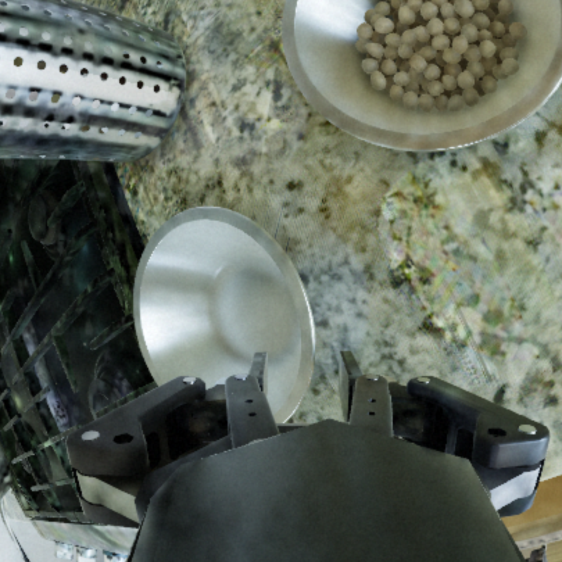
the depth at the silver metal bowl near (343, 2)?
18.7 cm.

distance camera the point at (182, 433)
13.6 cm.

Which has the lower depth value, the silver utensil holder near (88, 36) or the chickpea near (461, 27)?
The chickpea.

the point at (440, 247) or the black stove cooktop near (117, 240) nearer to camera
The point at (440, 247).

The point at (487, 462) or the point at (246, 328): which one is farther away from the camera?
The point at (246, 328).

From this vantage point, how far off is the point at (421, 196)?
20.7 cm.

